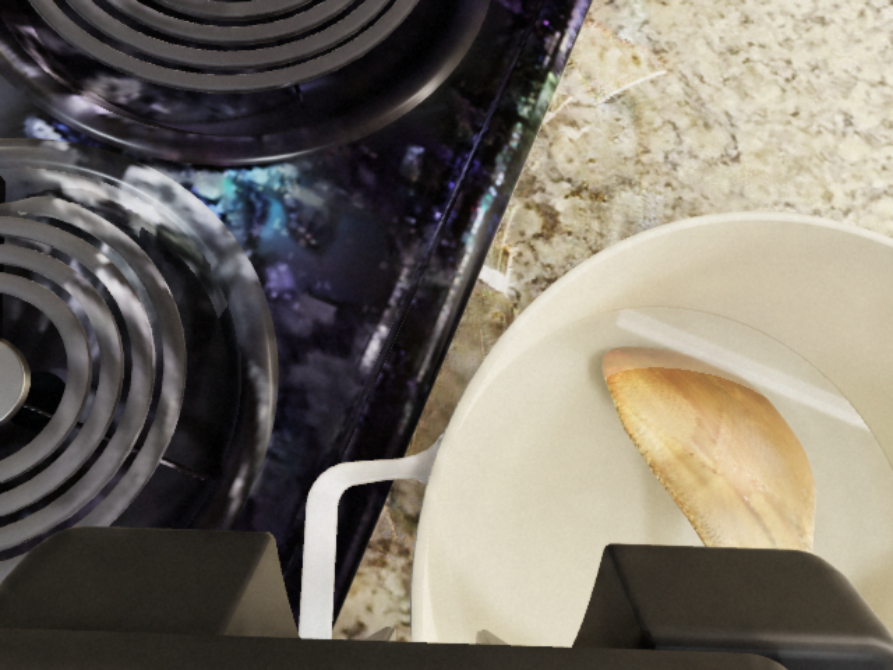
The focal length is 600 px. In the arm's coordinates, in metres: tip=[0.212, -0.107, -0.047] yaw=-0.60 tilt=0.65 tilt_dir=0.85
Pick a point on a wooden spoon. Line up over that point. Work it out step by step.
Wooden spoon: at (699, 464)
Spot straight below the gripper: (425, 611)
Error right in the image ≈ 0.106 m
Error up in the image ≈ 0.049 m
Image right, in the arm's axes = (cos(yaw), sin(yaw)) = (cos(-0.60), sin(-0.60)) = (0.825, -0.565)
Image up, in the arm's axes = (-sin(yaw), cos(yaw)) = (0.565, 0.825)
Move = error right · image right + error up · image up = 0.106 · (0.825, -0.565) + 0.049 · (0.565, 0.825) = (0.115, -0.019) m
New position = tip + move = (0.212, -0.107) + (0.115, -0.019) = (0.327, -0.126) m
Length of the move = √(0.115² + (-0.019)²) = 0.117 m
Lined up before moving (within 0.02 m)? 0.117 ≥ 0.02, so no
